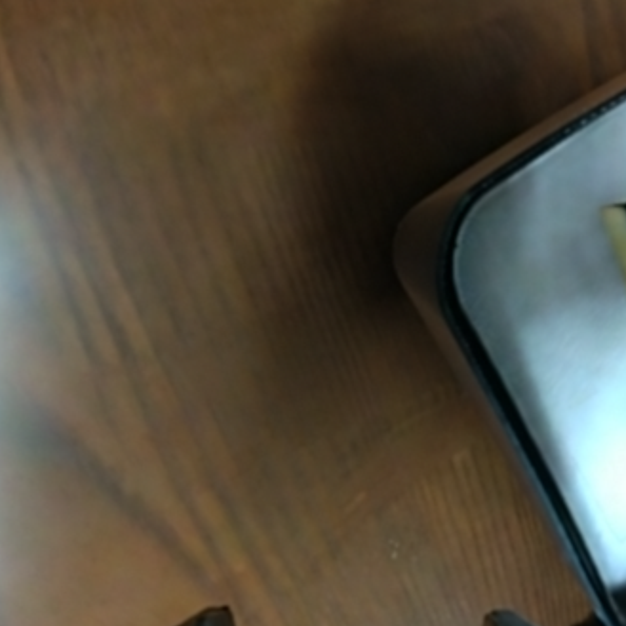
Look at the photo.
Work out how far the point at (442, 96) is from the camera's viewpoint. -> 15.7 cm
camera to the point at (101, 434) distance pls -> 14.4 cm
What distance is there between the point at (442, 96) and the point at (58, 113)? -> 10.5 cm
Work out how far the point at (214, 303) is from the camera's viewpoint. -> 14.8 cm
